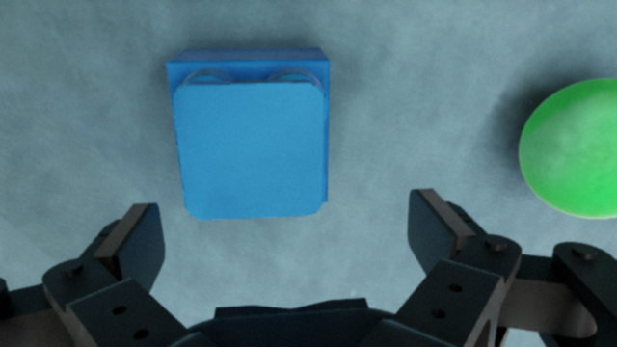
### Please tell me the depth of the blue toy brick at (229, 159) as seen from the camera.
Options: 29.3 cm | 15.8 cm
15.8 cm

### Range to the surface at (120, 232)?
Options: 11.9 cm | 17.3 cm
11.9 cm

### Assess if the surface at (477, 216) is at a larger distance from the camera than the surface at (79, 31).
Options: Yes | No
Yes

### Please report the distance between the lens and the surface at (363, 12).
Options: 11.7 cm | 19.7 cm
19.7 cm

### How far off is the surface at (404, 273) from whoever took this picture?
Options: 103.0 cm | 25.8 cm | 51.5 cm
25.8 cm

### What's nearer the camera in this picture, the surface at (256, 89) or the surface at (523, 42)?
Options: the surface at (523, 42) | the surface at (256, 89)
the surface at (256, 89)

